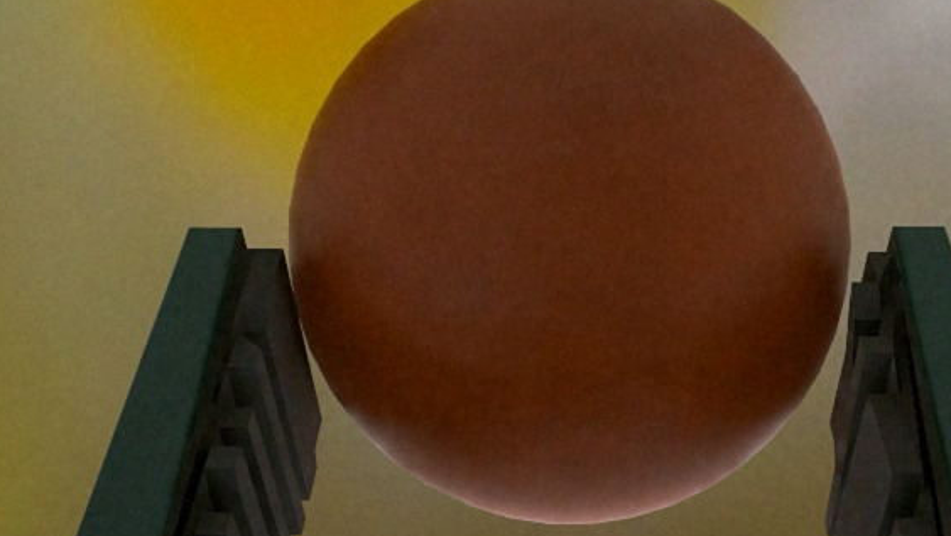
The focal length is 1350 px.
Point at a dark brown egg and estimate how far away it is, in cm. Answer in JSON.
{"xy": [657, 281], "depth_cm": 9.5}
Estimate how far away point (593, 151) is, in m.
0.10
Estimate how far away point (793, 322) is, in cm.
10.2
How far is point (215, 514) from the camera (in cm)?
8.8
